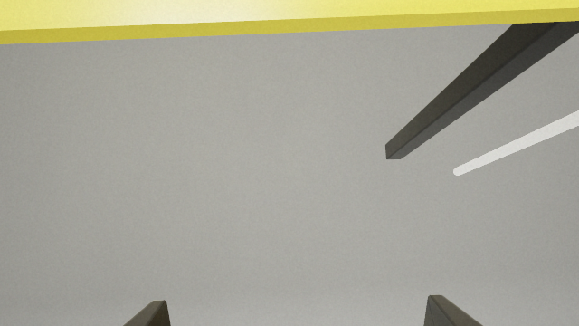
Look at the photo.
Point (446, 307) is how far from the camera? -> 0.094 m
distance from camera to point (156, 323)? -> 0.095 m
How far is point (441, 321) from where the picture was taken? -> 0.093 m
